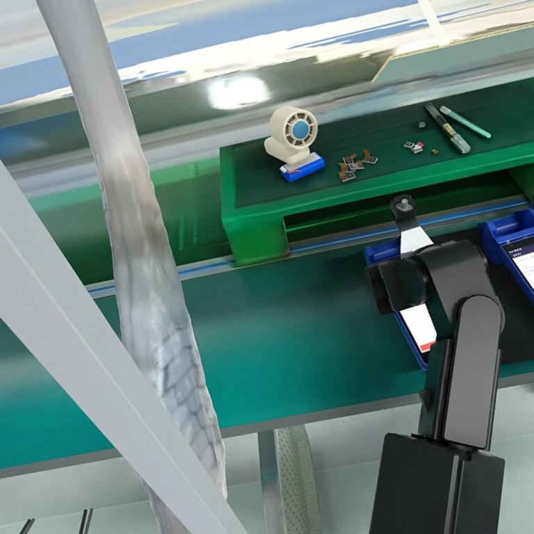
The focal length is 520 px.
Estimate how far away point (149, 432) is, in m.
0.278
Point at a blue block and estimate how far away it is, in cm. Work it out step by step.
Location: (314, 158)
Edge pixels: (283, 175), (322, 158)
Size in the image = √((322 - 283)² + (175 - 158)²) = 43 px
Real size ≈ 7.3 cm
Distance from the camera = focal length · real size / size in the image = 520 · 7.3 / 43 = 88.3 cm
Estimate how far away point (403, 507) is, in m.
0.481
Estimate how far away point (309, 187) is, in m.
0.854
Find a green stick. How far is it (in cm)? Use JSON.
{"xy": [486, 133], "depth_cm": 84.3}
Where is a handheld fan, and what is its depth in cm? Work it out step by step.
Location: (290, 131)
Edge pixels: (269, 126), (312, 142)
Size in the image = √((312 - 269)² + (142 - 126)²) = 46 px
Real size ≈ 7.7 cm
Distance from the camera = focal length · real size / size in the image = 520 · 7.7 / 46 = 87.0 cm
